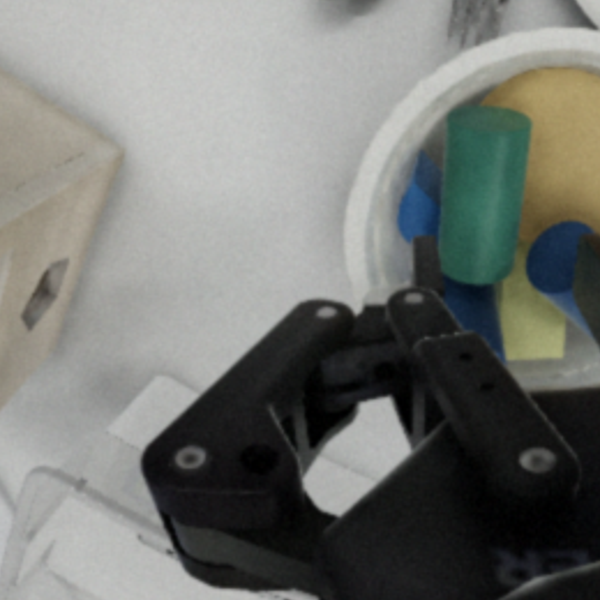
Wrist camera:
Prompt: What is the direct line distance between the green cylinder @ 474,211 and pixel 185,333 (cm)?
Response: 17.6cm

Prompt: What is the direct line distance between pixel 294,365 and pixel 264,441 (cm)?
Response: 2.1cm

Prompt: What is the direct line distance between pixel 594,471 and pixel 349,77 (cm)?
Response: 19.8cm

